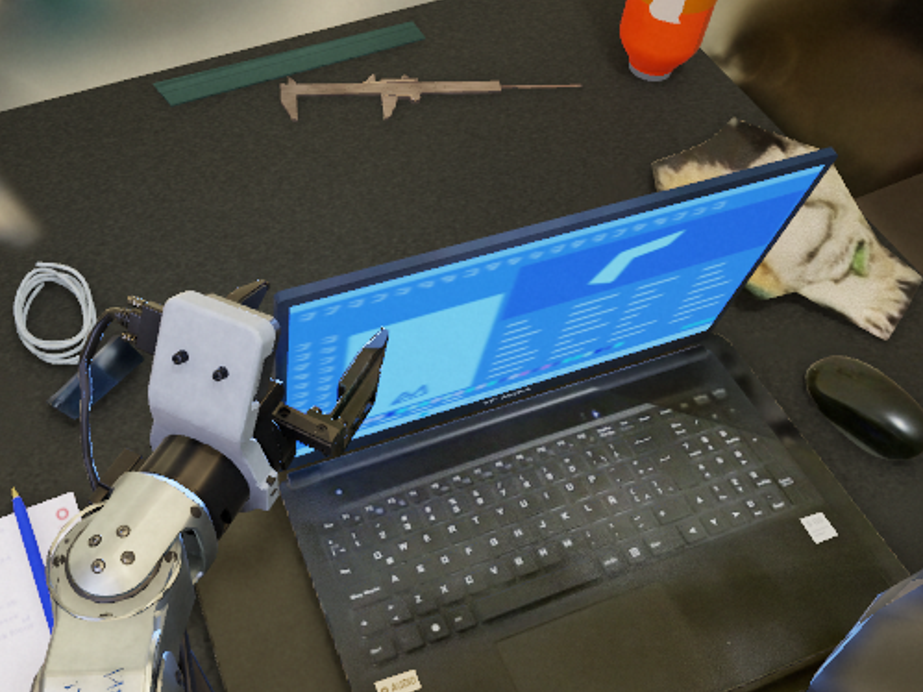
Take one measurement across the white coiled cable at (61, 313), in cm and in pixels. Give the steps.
True size ≈ 6.6 cm
Edges: (14, 313), (95, 313)
Size in the image = 95 − 14 = 81 px
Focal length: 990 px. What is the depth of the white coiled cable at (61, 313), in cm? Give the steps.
Distance from the camera = focal length × true size / size in the image = 990 × 6.6 / 81 = 80.7 cm
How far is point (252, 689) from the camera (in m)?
0.604
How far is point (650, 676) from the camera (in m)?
0.602
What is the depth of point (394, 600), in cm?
62.8
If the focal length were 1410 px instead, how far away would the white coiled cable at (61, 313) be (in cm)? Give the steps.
Distance from the camera = focal length × true size / size in the image = 1410 × 6.6 / 81 = 114.9 cm
